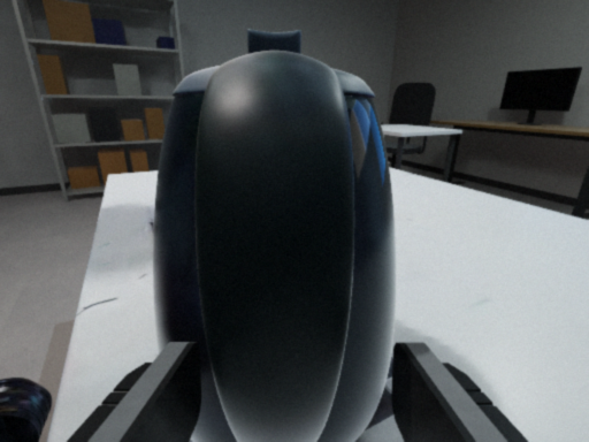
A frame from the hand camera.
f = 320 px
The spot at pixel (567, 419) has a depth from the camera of 0.206 meters.
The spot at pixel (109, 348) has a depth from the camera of 0.260 meters.
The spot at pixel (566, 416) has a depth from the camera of 0.208 meters.
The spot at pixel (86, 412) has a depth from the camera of 0.207 meters.
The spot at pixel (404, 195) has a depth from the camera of 0.689 meters.
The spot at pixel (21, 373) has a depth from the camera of 1.157 meters.
